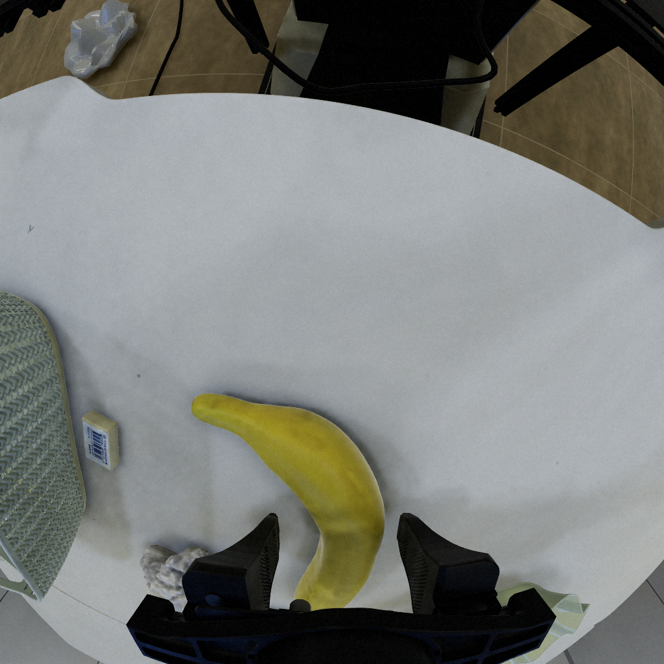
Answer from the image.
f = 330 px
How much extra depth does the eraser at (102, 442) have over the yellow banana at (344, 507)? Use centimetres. 2.8 cm
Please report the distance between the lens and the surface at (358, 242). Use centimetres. 13.2 cm
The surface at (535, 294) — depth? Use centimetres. 13.6 cm
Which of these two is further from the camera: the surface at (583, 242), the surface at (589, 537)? the surface at (589, 537)
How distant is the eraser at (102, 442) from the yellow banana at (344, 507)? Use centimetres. 14.2 cm
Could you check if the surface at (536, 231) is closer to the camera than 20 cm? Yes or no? yes
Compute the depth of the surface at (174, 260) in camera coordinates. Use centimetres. 13.5 cm
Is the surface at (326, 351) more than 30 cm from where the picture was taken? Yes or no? no
